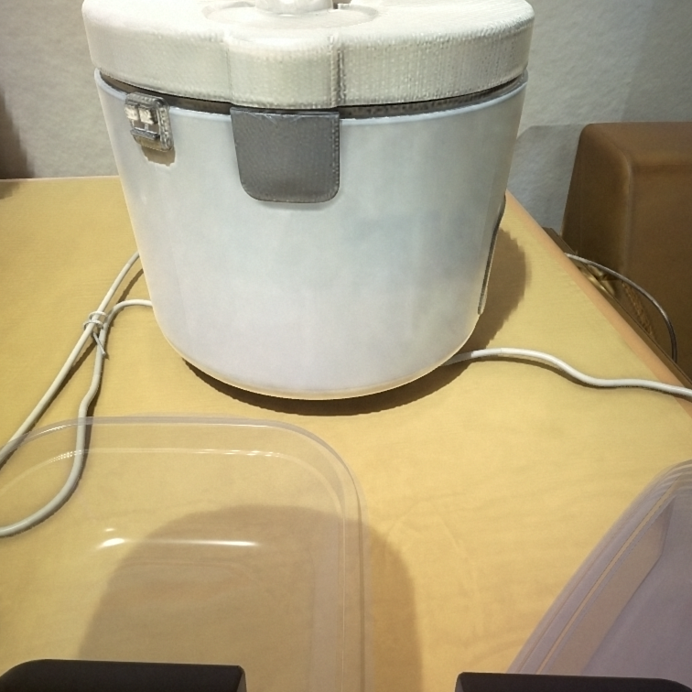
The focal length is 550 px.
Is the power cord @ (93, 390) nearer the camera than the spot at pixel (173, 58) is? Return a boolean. false
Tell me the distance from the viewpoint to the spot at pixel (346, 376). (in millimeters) 349 mm
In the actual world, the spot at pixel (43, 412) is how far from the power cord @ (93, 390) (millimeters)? 36 mm
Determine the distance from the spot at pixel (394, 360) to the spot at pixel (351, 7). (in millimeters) 194 mm
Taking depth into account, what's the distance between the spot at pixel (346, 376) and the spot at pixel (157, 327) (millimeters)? 199 mm
